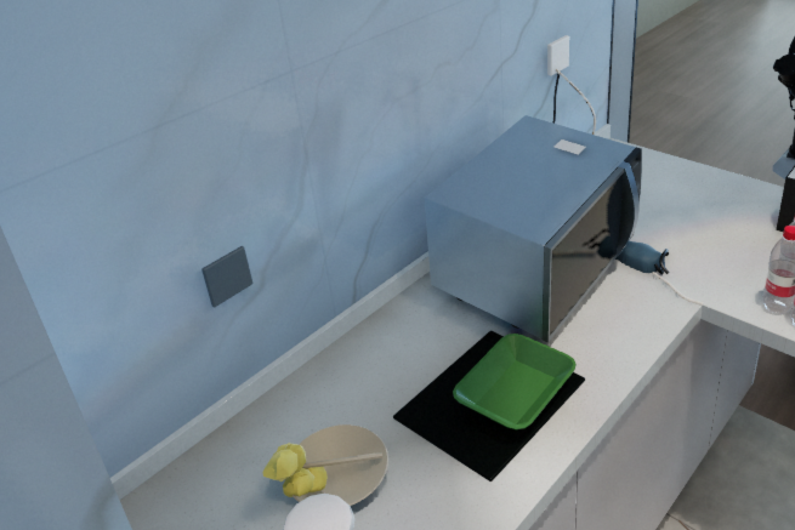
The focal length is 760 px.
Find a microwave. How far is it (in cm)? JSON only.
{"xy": [584, 191], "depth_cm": 155.2}
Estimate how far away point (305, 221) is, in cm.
146.6
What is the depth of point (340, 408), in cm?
145.2
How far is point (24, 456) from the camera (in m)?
0.736
